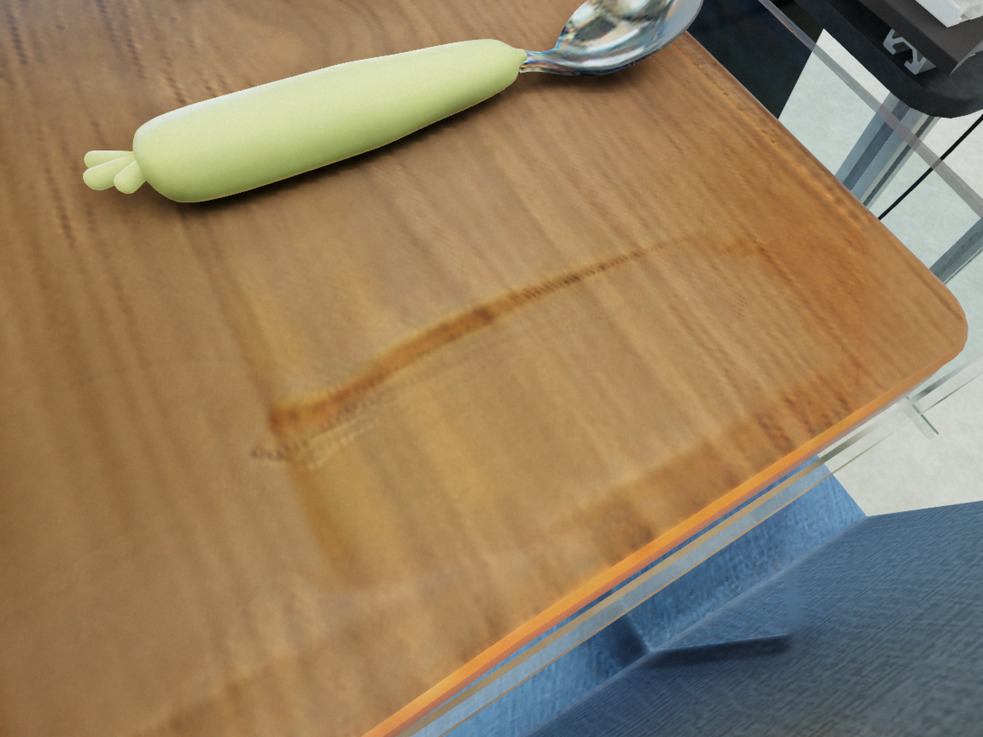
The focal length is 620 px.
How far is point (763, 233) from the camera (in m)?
0.152
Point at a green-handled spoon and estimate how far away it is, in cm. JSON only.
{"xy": [262, 154], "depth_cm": 13.1}
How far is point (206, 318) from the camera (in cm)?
12.7
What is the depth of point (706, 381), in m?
0.132
